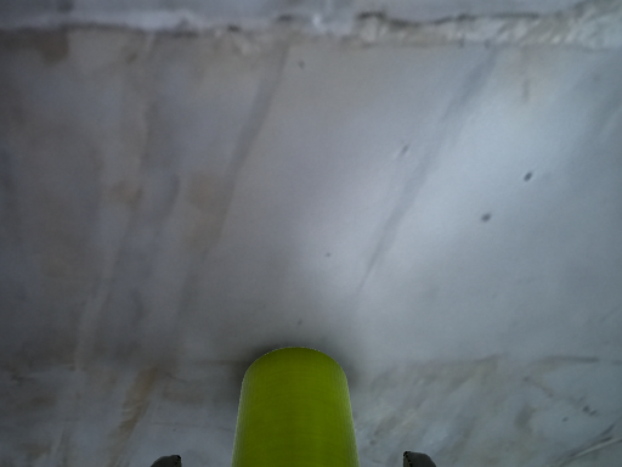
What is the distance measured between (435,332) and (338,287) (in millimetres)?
29

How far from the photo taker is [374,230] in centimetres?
9.5

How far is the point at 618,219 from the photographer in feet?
0.315

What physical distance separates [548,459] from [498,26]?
0.129 meters

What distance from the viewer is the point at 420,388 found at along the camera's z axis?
0.117 metres

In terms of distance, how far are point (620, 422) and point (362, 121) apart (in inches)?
4.82

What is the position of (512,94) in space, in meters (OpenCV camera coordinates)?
(0.040, -0.027, 0.083)

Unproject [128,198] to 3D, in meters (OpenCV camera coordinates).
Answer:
(-0.039, -0.007, 0.089)

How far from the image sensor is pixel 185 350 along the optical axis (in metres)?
0.108

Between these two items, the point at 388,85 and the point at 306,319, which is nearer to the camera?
the point at 388,85

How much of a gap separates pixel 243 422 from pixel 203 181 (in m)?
0.054

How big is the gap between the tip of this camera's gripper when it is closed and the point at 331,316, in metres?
0.035

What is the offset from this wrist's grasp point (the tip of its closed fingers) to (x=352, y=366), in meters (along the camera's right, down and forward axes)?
(0.014, -0.018, 0.018)

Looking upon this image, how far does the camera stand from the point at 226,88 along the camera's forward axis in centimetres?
8.0

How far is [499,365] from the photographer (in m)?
0.114

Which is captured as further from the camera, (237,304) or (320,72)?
(237,304)

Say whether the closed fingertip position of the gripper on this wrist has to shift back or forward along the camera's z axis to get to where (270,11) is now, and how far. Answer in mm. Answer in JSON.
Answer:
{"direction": "back", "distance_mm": 19}

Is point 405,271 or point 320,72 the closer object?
point 320,72

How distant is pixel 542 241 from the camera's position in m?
0.098

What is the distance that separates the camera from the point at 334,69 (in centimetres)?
7.9

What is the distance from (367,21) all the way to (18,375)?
0.119 metres

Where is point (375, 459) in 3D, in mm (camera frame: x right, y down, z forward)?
(20, 69, 130)

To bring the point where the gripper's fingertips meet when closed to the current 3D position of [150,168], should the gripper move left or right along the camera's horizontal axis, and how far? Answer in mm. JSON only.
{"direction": "left", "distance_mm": 30}

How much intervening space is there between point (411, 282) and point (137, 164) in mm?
67

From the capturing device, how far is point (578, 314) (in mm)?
108
